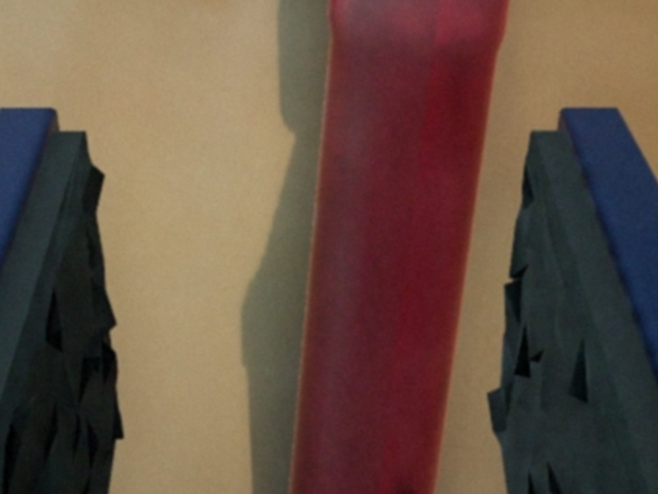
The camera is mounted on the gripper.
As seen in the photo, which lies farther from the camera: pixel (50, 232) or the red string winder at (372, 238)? red string winder at (372, 238)
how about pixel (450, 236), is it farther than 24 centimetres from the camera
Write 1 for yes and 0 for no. 0
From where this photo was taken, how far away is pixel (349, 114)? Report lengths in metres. 0.097
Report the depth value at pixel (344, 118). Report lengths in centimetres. 9.7
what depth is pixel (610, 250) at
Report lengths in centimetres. 6.4
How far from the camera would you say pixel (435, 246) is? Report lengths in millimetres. 99
